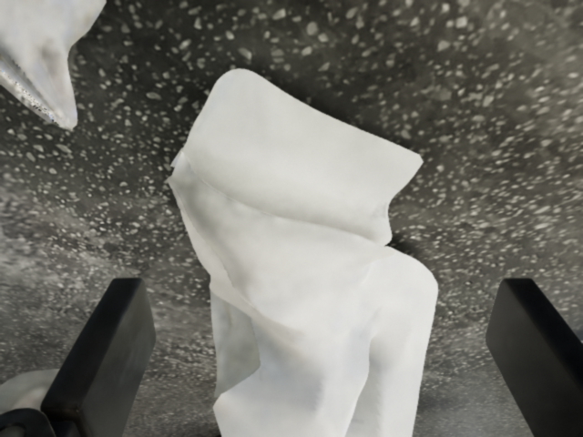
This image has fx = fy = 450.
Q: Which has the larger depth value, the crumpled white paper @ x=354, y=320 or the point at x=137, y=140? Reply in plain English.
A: Out of the crumpled white paper @ x=354, y=320 and the point at x=137, y=140, the one further from the camera is the crumpled white paper @ x=354, y=320.
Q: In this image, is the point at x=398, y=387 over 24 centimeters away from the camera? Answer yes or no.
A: no
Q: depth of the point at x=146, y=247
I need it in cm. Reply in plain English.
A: The point at x=146, y=247 lies at roughly 18.1 centimeters from the camera.
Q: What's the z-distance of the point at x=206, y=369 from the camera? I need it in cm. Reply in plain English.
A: By my estimate, the point at x=206, y=369 is 28.3 centimeters from the camera.
